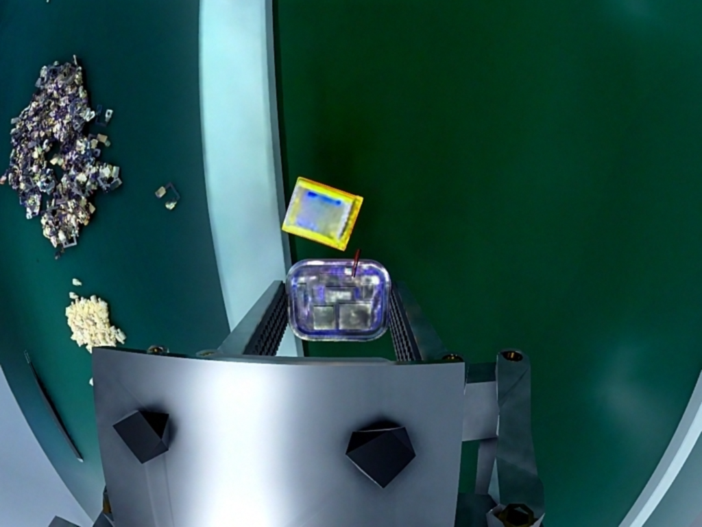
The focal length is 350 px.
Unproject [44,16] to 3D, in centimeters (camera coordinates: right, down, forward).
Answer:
(-23.5, -18.9, 14.7)

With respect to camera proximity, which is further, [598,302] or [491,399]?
[598,302]

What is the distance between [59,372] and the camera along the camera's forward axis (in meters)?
0.224

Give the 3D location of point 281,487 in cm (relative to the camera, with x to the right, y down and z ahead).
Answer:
(-0.5, 1.5, 2.0)

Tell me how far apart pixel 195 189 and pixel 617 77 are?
0.303 m

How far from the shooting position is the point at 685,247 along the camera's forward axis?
0.709 feet

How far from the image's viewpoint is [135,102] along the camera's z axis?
0.172 meters

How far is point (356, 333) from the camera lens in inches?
6.82

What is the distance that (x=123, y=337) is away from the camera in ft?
0.688

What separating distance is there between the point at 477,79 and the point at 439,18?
0.152 ft

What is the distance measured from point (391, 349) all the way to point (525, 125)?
17.4 cm

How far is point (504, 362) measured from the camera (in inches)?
3.45

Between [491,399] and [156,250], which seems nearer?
[491,399]

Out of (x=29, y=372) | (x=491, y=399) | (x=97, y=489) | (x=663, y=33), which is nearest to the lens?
(x=491, y=399)

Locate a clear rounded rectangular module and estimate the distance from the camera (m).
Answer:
[345,302], 0.169 m

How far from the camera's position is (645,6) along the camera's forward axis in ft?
0.530

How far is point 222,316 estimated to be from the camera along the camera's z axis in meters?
0.208

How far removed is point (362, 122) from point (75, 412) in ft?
1.134
